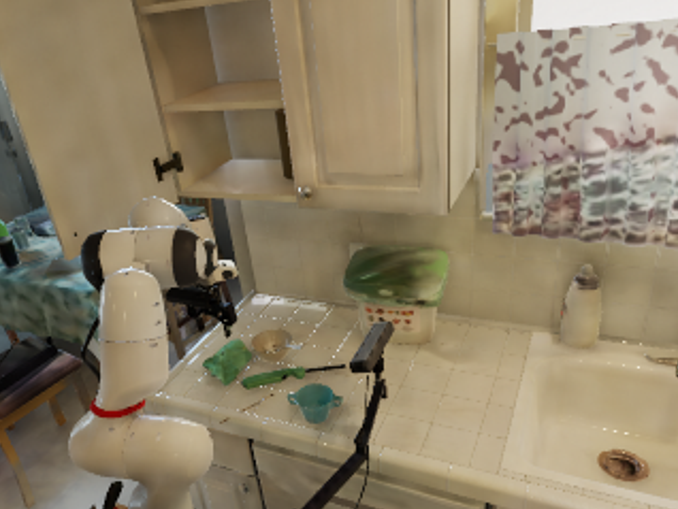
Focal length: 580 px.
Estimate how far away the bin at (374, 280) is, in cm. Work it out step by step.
Actual size ≈ 26.8 cm
Edge pixels: (345, 290), (443, 298)
Size in the image = √((443 - 345)² + (298 - 290)²) = 98 px
Distance = focal length · actual size / size in the image = 580 · 26.8 / 98 = 158.6 cm
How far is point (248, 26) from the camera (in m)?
1.640
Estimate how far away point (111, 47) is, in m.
1.393
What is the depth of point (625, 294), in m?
1.524
